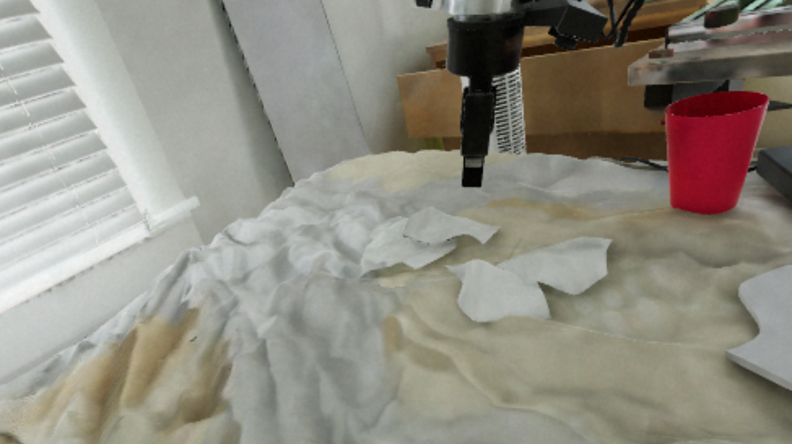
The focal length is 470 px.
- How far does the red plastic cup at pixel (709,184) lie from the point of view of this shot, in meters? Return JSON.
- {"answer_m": 0.462}
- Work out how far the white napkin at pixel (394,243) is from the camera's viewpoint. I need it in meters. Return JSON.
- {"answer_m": 0.612}
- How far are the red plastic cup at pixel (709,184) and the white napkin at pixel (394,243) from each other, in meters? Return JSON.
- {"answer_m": 0.327}
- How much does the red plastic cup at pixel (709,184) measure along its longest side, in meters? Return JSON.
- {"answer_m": 0.122}
